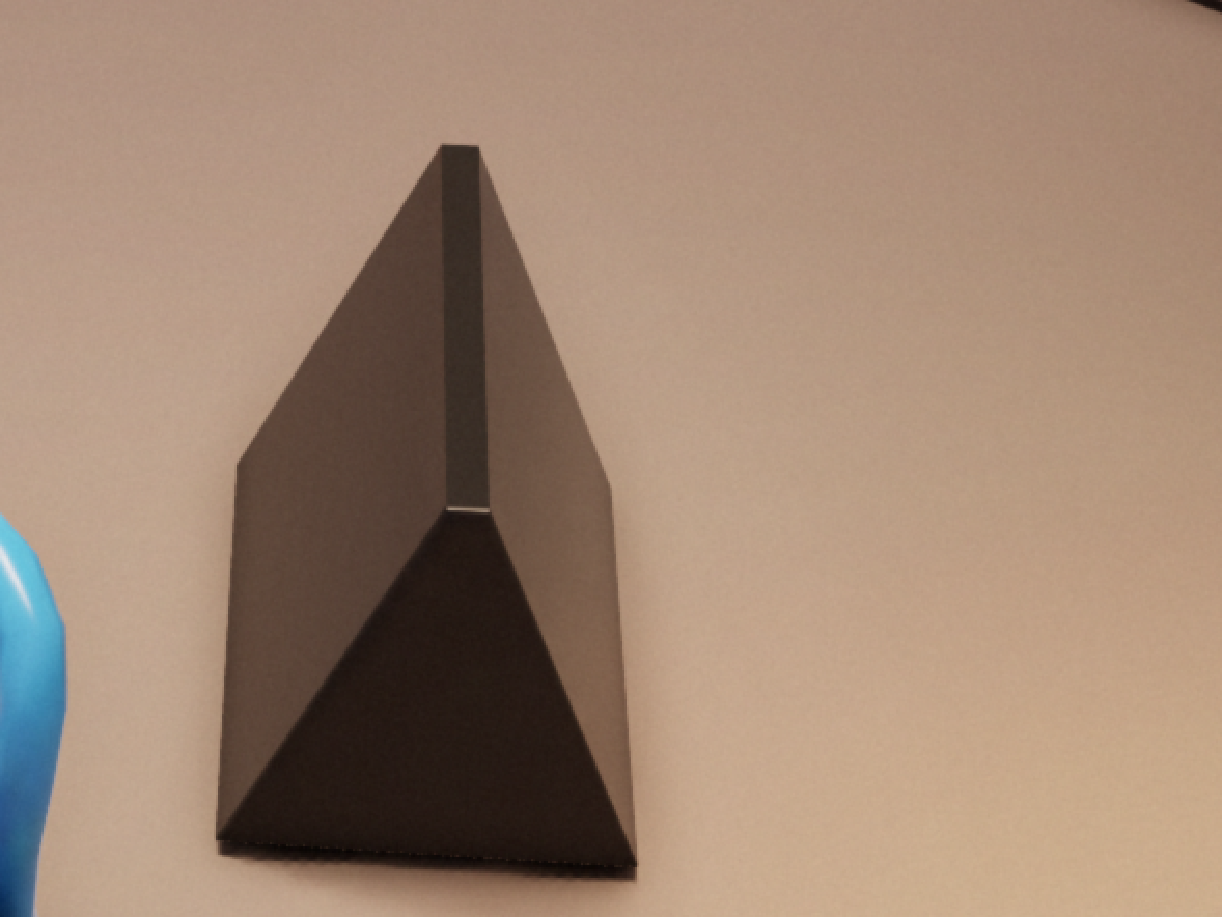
depth reading for the black triangular block at (x=422, y=615): 0.26 metres
true width of the black triangular block at (x=422, y=615): 0.03 metres
